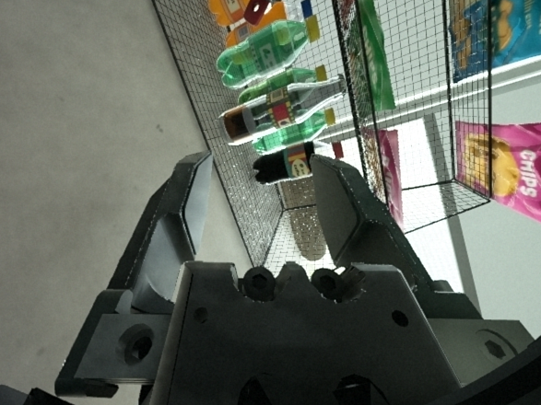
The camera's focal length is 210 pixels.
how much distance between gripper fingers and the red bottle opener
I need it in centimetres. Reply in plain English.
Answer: The distance from the fingertips to the red bottle opener is 20.2 cm.
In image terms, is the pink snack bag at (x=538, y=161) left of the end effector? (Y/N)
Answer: N
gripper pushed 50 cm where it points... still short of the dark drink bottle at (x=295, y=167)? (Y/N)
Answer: N
